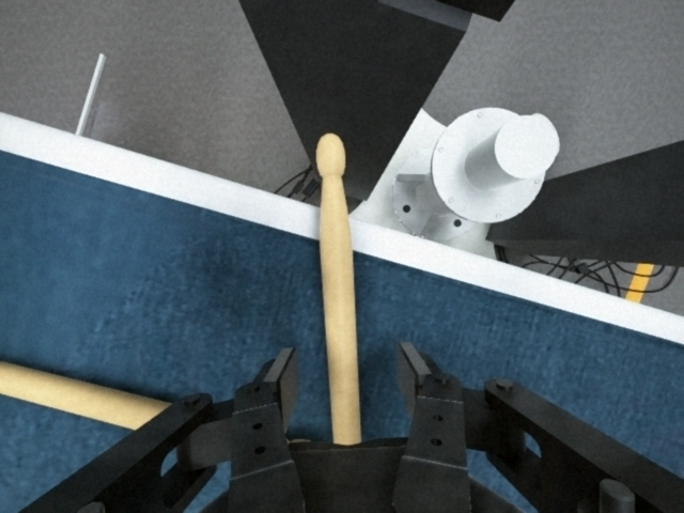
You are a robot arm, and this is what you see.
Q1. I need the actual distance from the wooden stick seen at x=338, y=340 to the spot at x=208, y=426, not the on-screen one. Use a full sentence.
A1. The 3D distance between the wooden stick seen at x=338, y=340 and the spot at x=208, y=426 comes to 0.069 meters.

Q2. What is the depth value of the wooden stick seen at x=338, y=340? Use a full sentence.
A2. The camera's distance to the wooden stick seen at x=338, y=340 comes out to 0.148 meters.

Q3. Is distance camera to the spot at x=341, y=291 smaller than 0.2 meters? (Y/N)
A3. Y

